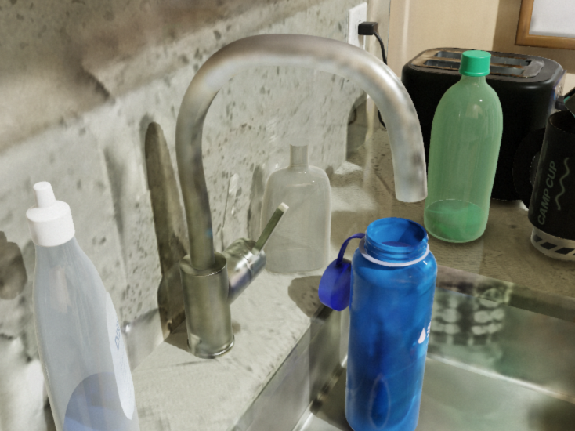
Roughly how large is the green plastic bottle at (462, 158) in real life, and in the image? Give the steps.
Physical size ≈ 22.3 cm
Endpoints: (452, 242), (473, 76)
Size in the image = √((473 − 452)² + (242 − 76)²) = 167 px
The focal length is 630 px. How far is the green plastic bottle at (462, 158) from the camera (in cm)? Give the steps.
Distance = focal length × physical size / size in the image = 630 × 22.3 / 167 = 84.1 cm
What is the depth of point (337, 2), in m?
0.949
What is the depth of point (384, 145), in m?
1.181
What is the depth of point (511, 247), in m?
0.860
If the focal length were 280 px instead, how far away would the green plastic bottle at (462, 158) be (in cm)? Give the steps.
Distance = focal length × physical size / size in the image = 280 × 22.3 / 167 = 37.4 cm
